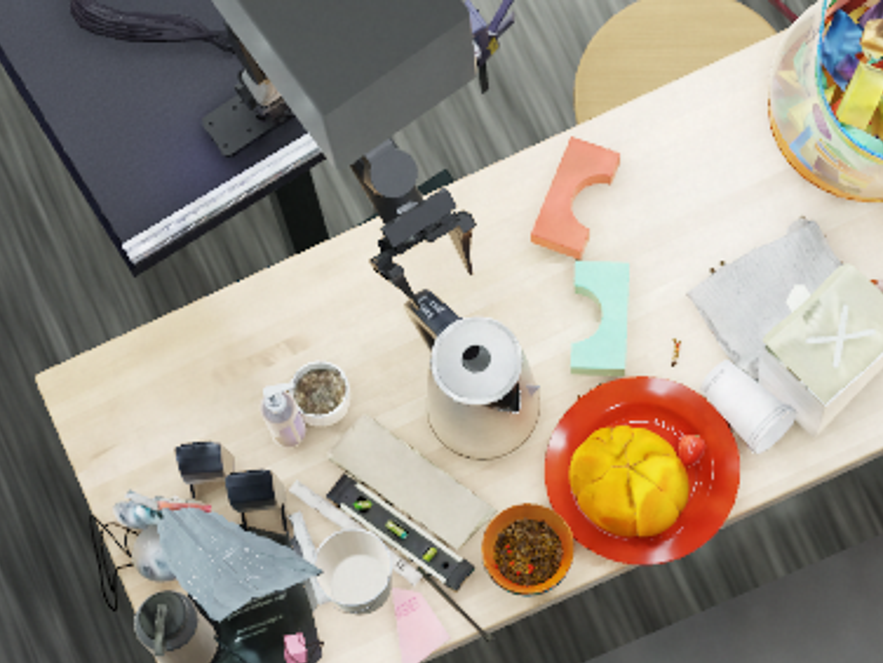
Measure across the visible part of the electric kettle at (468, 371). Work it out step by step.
Real size ≈ 12.9 cm
Endpoints: (427, 380), (526, 359)
Apparent size = sqrt((526 - 427)^2 + (380 - 359)^2) = 101 px
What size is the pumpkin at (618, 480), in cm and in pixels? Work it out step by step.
Real size ≈ 15.2 cm
Endpoints: (571, 480), (688, 480)
Apparent size = 688 - 571 = 117 px
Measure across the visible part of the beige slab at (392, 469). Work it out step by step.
Real size ≈ 22.4 cm
Endpoints: (345, 434), (476, 532)
Apparent size = sqrt((476 - 345)^2 + (532 - 434)^2) = 164 px
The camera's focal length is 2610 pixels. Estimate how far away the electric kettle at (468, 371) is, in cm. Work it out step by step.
Depth = focal length * real size / apparent size = 2610 * 12.9 / 101 = 333.4 cm
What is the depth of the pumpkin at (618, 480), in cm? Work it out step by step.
Depth = focal length * real size / apparent size = 2610 * 15.2 / 117 = 339.1 cm
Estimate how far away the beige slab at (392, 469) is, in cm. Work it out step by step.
Depth = focal length * real size / apparent size = 2610 * 22.4 / 164 = 356.5 cm
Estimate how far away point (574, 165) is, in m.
3.577
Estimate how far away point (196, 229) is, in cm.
370.7
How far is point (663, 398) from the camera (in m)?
3.512
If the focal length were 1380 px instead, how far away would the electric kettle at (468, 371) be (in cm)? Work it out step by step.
Depth = focal length * real size / apparent size = 1380 * 12.9 / 101 = 176.3 cm
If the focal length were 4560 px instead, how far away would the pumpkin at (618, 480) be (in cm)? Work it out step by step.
Depth = focal length * real size / apparent size = 4560 * 15.2 / 117 = 592.4 cm
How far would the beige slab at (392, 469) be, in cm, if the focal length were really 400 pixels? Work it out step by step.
Depth = focal length * real size / apparent size = 400 * 22.4 / 164 = 54.6 cm
